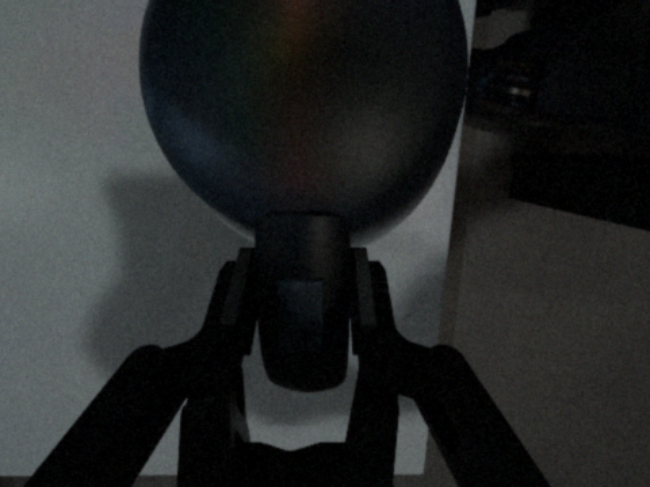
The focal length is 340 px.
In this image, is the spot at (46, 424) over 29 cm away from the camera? Yes
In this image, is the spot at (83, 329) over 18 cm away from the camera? Yes
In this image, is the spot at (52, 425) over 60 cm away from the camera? No
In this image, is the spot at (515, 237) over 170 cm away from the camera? No
